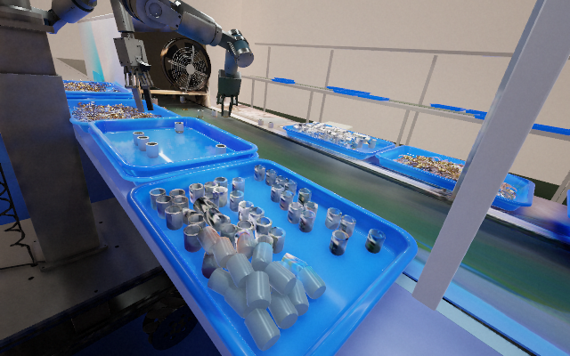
How far is the cylinder located at (236, 198) from the blue tray located at (119, 144)? Roughly is fine. Write numbers in words.
Answer: Forty centimetres
How far is pixel (23, 321) from pixel (204, 296)? Roughly is fine. Write numbers in words.
Answer: Seventy-two centimetres
How far is pixel (201, 82) from pixel (31, 154)? Roughly is fine. Write numbers in words.
Answer: Eighty-one centimetres
How far is pixel (48, 229) from pixel (408, 147)? Roughly is fine. Write numbers in words.
Answer: One hundred nineteen centimetres
